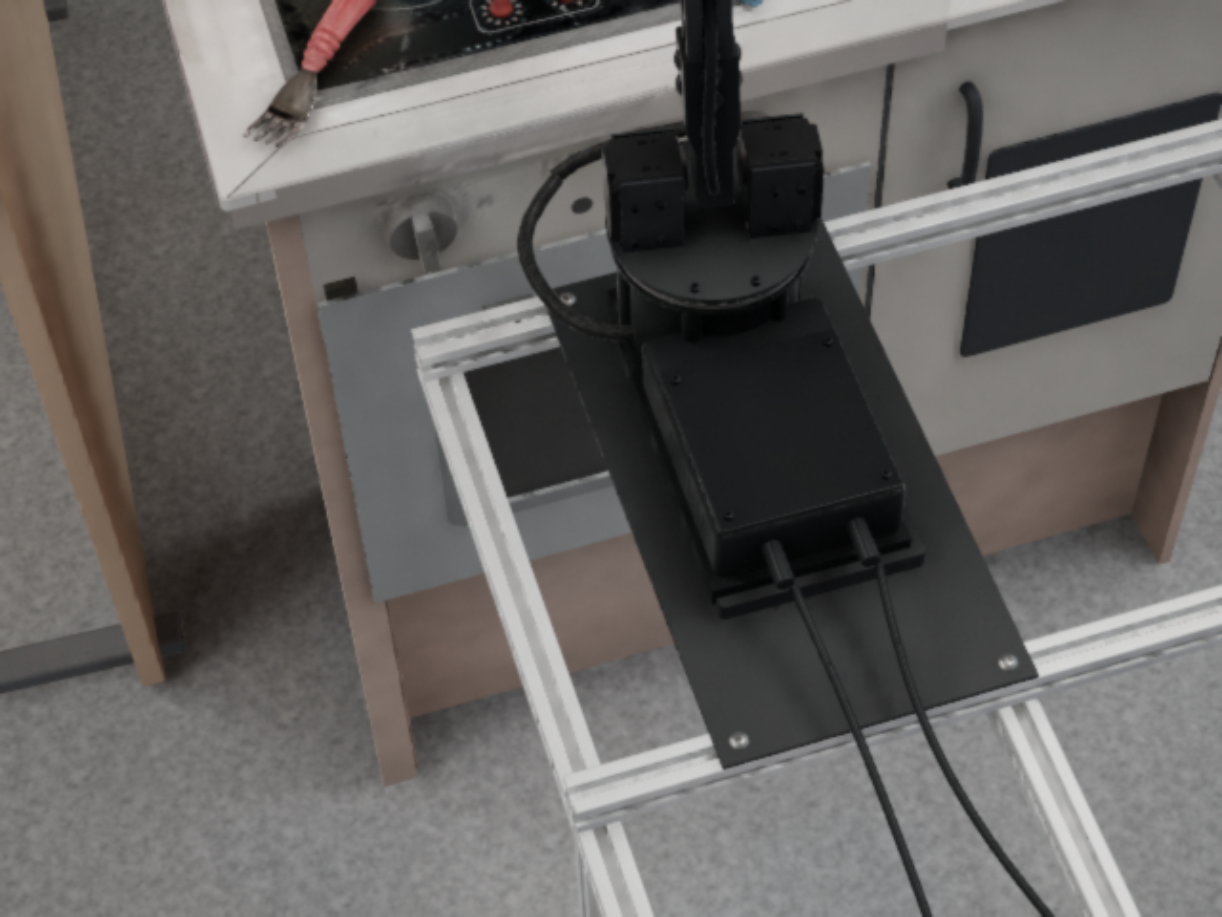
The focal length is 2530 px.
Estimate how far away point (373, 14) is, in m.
1.37
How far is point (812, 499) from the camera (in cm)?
112.3
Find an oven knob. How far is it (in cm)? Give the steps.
Position in the image: (403, 226)
Edge pixels: (387, 211), (450, 242)
Apparent span = √((450 - 387)² + (242 - 211)²) = 70 px
Actual span ≈ 4.0 cm
Depth = focal length · actual span / apparent span = 2530 · 4.0 / 70 = 144.6 cm
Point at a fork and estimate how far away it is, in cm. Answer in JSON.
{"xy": [346, 12], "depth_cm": 134.7}
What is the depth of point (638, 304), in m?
1.19
